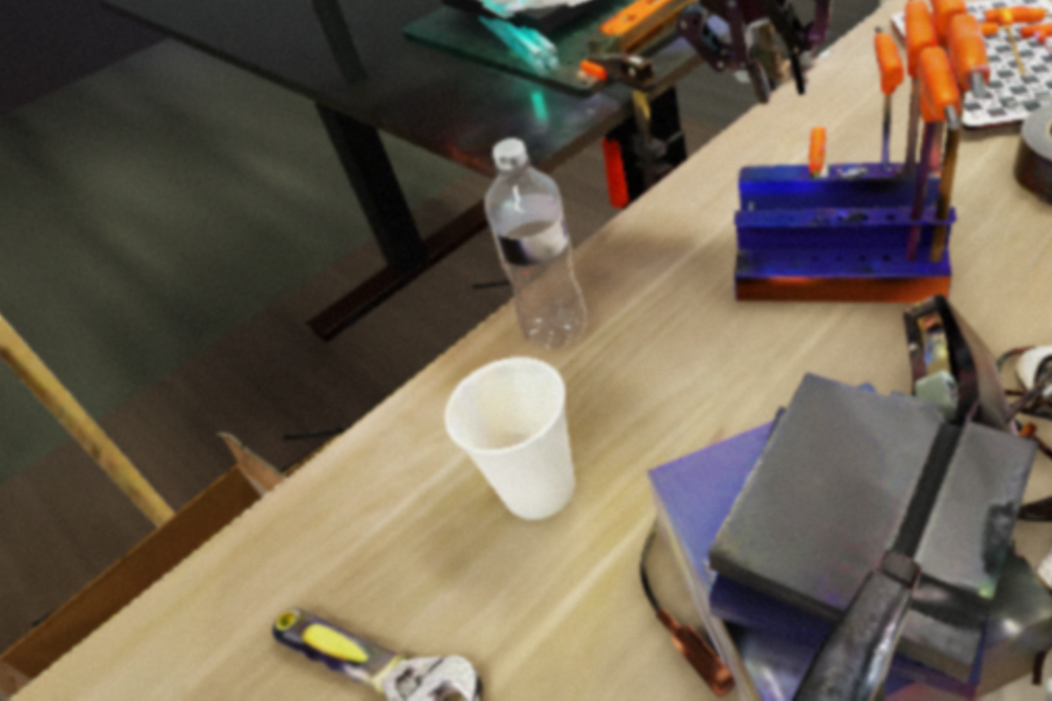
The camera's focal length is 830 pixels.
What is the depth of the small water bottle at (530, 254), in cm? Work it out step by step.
True size ≈ 6.3 cm
Edge pixels: (501, 262), (571, 245)
Apparent size = √((571 − 501)² + (262 − 245)²) = 72 px
Distance from the camera = focal length × true size ÷ apparent size = 830 × 6.3 ÷ 72 = 72.6 cm
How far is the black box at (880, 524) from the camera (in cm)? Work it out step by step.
True size ≈ 14.6 cm
Edge pixels: (745, 484), (1004, 562)
Apparent size = √((1004 − 745)² + (562 − 484)²) = 270 px
Distance from the camera = focal length × true size ÷ apparent size = 830 × 14.6 ÷ 270 = 44.9 cm
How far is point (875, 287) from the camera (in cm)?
74.9
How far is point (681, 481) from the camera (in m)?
0.557
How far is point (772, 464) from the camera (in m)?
0.510
